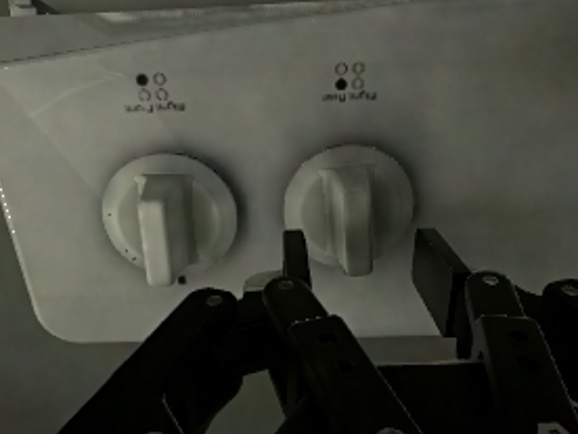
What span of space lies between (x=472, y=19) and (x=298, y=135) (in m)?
0.077

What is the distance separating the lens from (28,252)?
0.207 metres

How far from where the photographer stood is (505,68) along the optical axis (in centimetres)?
18.3

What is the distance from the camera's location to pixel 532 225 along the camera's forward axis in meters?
0.209

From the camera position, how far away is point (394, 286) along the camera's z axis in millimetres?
218

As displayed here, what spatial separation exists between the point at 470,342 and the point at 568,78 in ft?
0.391

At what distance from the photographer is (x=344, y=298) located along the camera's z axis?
0.220 m

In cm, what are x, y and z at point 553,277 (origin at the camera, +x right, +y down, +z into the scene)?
(12.3, 2.9, 21.9)

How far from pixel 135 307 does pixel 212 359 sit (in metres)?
0.113

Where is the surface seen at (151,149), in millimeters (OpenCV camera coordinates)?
(-54, -26, 191)

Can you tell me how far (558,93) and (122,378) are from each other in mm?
185

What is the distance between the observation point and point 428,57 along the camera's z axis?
0.181 metres

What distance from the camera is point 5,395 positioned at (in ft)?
1.106

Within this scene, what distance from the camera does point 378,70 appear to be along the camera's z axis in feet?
0.596

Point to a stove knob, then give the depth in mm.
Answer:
[357,225], 170 mm
